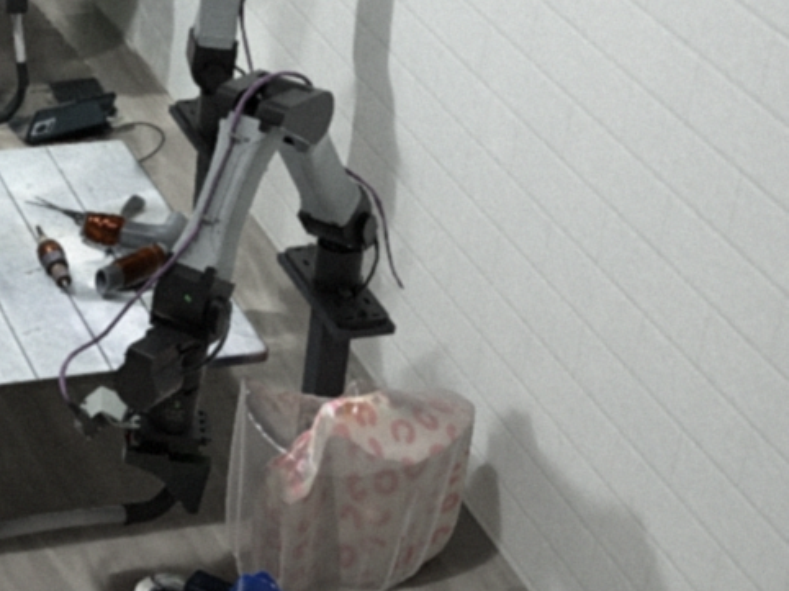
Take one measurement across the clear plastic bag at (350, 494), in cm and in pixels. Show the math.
True size ≈ 30.2 cm
Edges: (227, 482), (459, 506)
Size in pixels = √((459 - 227)² + (506 - 482)²) = 233 px
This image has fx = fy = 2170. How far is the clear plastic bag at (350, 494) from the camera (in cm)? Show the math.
Distance from the camera = focal length × true size / size in pixels = 2170 × 30.2 / 233 = 281.3 cm
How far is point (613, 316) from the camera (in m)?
2.490
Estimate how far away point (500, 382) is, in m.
2.789
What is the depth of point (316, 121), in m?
2.458
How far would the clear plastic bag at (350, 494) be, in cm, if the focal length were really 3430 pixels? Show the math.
Distance from the camera = focal length × true size / size in pixels = 3430 × 30.2 / 233 = 444.6 cm
